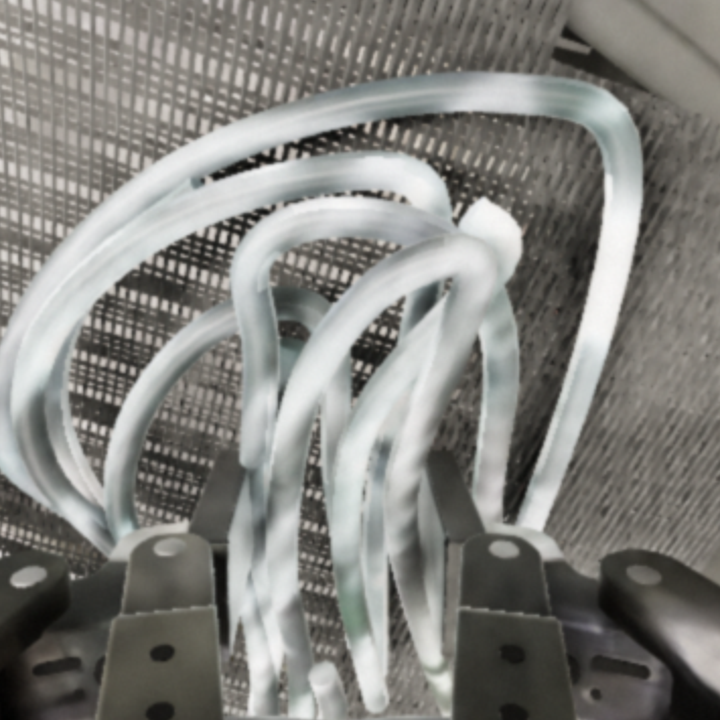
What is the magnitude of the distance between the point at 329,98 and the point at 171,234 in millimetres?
35

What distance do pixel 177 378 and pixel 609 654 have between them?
8.7cm

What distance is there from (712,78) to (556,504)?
0.108m

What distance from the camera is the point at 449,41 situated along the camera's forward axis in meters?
0.119

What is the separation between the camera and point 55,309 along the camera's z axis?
12.6 centimetres

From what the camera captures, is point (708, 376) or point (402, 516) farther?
point (708, 376)

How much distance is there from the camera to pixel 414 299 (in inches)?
5.21

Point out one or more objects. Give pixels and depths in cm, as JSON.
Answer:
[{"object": "looped grey cables", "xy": [286, 418], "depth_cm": 12.5}]

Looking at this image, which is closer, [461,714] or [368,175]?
[461,714]

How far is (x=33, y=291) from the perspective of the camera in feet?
0.442

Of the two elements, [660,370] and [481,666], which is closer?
[481,666]

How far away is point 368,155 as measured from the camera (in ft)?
0.384

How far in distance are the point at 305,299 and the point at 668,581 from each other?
7.4 cm

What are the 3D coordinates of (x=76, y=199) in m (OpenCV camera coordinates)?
(-0.059, -0.033, 0.145)

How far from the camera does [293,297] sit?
0.432 feet

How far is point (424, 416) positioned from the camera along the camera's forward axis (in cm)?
11.8

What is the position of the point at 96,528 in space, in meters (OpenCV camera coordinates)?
(-0.057, 0.036, 0.154)

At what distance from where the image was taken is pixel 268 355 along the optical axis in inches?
4.89
